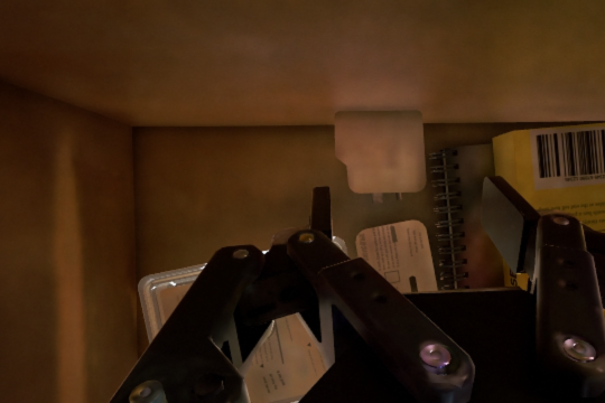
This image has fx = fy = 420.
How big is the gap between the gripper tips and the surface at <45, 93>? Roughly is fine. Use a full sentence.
The distance from the fingertips to the surface at <45, 93> is 0.16 meters.

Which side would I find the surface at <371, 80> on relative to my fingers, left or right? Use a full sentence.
To reach the surface at <371, 80>, the hand has to go left.

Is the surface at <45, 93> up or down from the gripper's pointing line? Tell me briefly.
It's up in the gripper's frame.

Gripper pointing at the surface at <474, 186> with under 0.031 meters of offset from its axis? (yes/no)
No

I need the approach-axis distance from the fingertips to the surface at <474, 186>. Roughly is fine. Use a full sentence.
Along where the gripper points, the separation between its tips and the surface at <474, 186> is 0.08 meters.

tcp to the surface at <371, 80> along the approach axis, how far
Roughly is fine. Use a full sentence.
Depth-wise, along the approach, the surface at <371, 80> lies in front of the fingers by 0.02 meters.

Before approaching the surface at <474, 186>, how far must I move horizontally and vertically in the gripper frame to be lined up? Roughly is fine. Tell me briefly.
Shift 0.06 meters to the right and 0.03 meters down.

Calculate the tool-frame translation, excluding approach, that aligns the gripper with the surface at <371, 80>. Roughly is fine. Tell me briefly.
You'd move 0.01 meters to the left and 0.04 meters up.

